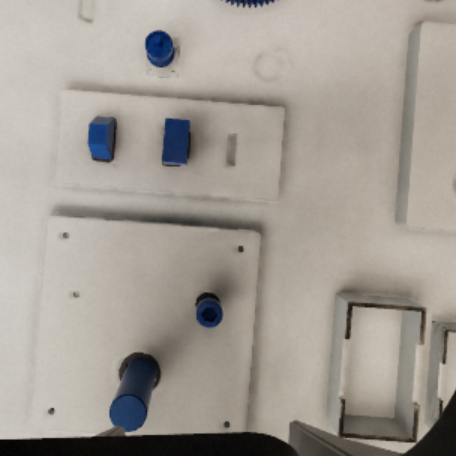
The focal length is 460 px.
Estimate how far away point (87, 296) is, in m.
0.235
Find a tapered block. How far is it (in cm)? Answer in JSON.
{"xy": [102, 144], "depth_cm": 21.9}
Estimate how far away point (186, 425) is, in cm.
23.5
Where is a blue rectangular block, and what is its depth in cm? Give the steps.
Position in the image: (171, 137)
Opposite edges: (174, 164), (178, 118)
Size in the image = √((178 − 174)² + (164 − 118)²) = 46 px
Physical size ≈ 2.2 cm
Depth = focal length × physical size ÷ size in the image = 460 × 2.2 ÷ 46 = 22.0 cm
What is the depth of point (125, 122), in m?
0.236
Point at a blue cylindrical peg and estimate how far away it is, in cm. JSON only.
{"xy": [129, 414], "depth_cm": 19.3}
